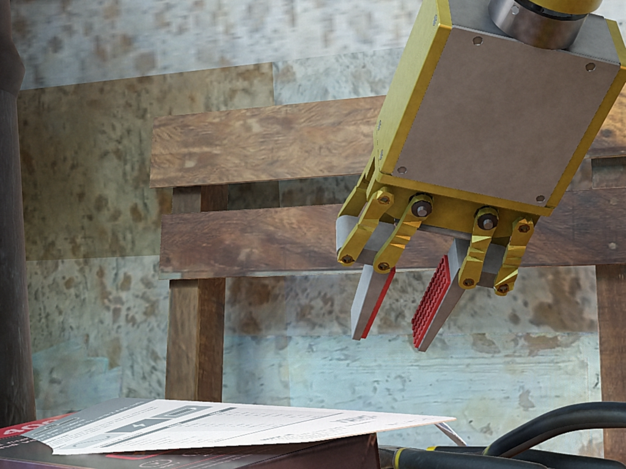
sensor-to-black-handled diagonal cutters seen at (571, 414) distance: 24.7 inches
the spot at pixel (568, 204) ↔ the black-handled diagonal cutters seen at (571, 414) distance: 7.5 inches
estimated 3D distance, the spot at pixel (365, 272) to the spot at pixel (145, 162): 17.5 inches
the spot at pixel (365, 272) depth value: 24.9 inches
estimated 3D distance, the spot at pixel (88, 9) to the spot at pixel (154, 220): 8.1 inches
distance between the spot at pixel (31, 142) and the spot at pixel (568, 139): 26.0 inches
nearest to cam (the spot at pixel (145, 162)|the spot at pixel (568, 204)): The spot at pixel (568, 204)
